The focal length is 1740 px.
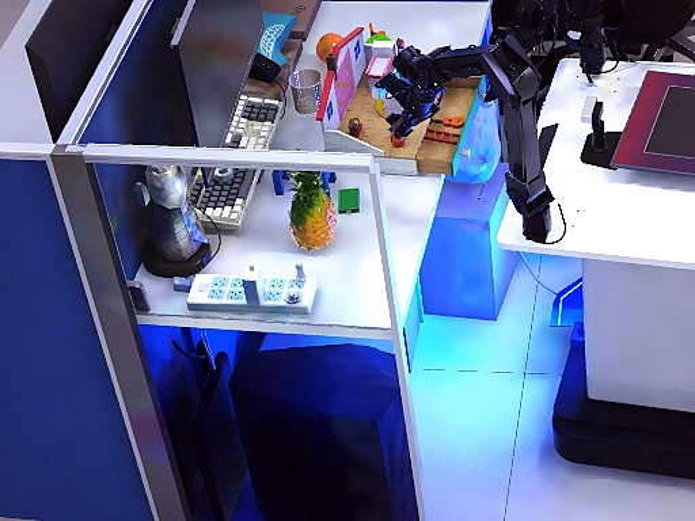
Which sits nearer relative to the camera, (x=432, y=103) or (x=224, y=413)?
(x=432, y=103)

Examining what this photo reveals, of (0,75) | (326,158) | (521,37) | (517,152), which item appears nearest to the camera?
(326,158)

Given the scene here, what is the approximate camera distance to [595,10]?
155.51 inches

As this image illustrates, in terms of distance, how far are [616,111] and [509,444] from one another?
86.1 cm

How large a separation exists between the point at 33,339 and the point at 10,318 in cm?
7.1

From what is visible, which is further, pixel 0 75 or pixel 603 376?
pixel 0 75

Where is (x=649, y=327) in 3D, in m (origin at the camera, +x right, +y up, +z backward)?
(0.676, -0.150, -3.887)

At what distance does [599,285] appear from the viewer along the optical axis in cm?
384.8

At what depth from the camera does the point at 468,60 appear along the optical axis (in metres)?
3.466

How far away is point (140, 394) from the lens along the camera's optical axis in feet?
12.315

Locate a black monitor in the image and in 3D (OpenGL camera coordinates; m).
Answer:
(224, 50), at (-0.266, 0.454, -3.759)

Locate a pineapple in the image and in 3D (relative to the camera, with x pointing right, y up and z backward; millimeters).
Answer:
(306, 231), at (-88, 62, -3676)

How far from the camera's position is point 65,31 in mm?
3607

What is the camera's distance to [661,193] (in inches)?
146.53

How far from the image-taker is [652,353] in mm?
3938

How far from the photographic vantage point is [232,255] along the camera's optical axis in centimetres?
374.2

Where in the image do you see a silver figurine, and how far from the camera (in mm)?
[181,255], 3688 mm

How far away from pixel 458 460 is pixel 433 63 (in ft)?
3.576

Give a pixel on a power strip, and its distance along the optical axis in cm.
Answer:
(245, 299), 358.6 cm

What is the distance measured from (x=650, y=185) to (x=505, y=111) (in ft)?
1.509

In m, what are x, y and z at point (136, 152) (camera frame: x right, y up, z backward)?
(-0.402, 0.205, -3.303)

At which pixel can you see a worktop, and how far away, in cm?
(348,196), 382.7 cm
